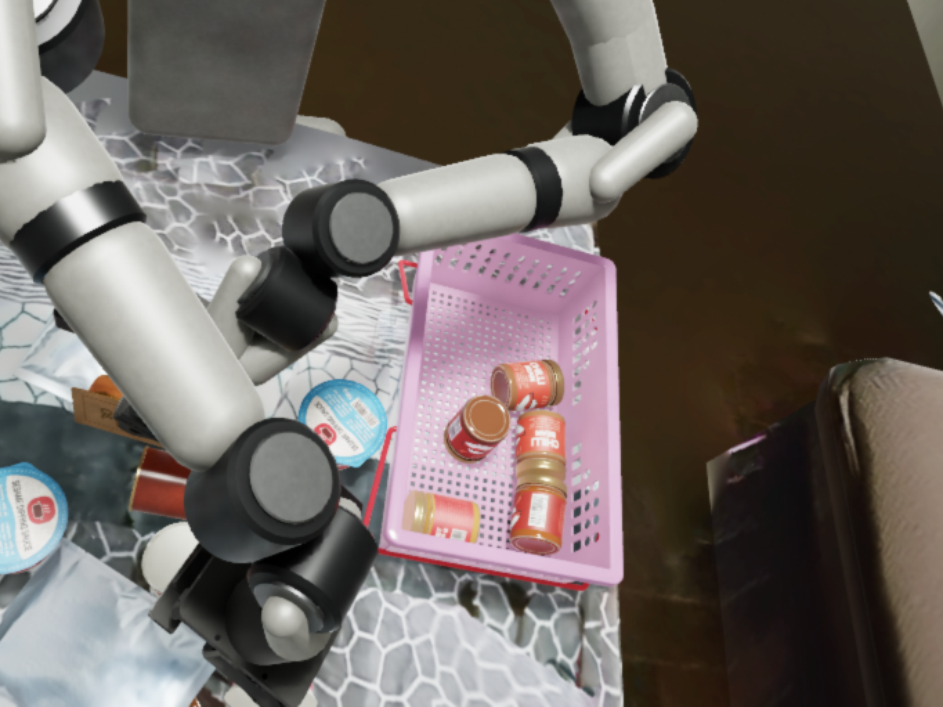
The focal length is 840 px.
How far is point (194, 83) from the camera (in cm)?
80.7
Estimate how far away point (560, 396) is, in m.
0.846
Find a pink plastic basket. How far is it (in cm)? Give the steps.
Position in the image: (602, 412)
Edges: (399, 391), (619, 421)
Apparent span = √((619 - 399)² + (421 - 391)²) = 222 px
True span ≈ 21.1 cm
Depth = focal length · true span / apparent span = 840 · 21.1 / 222 = 79.8 cm
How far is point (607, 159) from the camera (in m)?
0.636
